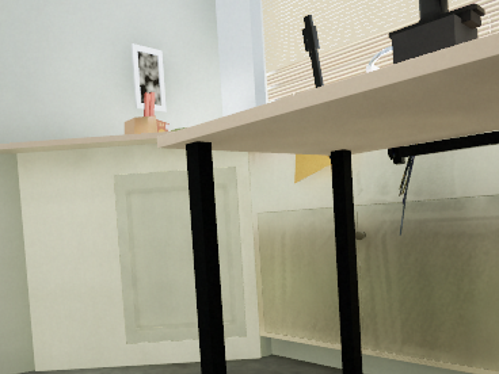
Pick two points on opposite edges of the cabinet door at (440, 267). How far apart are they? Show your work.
True size ≈ 48.5 cm
Edge pixels: (438, 199), (444, 361)
Size in pixels = √((444 - 438)² + (361 - 199)²) = 162 px
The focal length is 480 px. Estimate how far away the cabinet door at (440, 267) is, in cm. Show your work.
Depth = focal length × true size / size in pixels = 480 × 48.5 / 162 = 143.7 cm
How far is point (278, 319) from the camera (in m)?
1.894
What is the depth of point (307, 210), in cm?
175.1
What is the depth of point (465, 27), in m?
1.059
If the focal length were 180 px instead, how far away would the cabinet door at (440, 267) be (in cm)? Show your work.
Depth = focal length × true size / size in pixels = 180 × 48.5 / 162 = 53.9 cm
